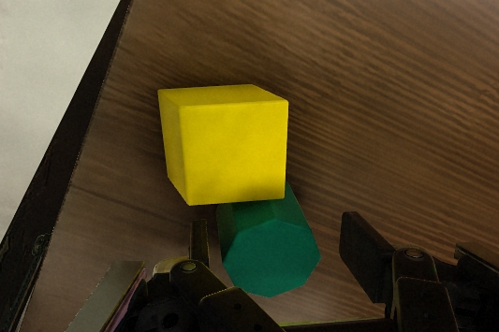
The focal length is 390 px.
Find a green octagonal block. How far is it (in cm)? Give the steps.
Position in the image: (276, 242)
Endpoints: (222, 258), (310, 228)
Apparent size = sqrt((310 - 222)^2 + (258 - 228)^2) = 93 px
Physical size ≈ 3.6 cm
Depth = focal length * physical size / apparent size = 390 * 3.6 / 93 = 15.1 cm
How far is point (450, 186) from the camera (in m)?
0.192
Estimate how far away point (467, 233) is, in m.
0.207
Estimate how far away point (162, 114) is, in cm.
15.9
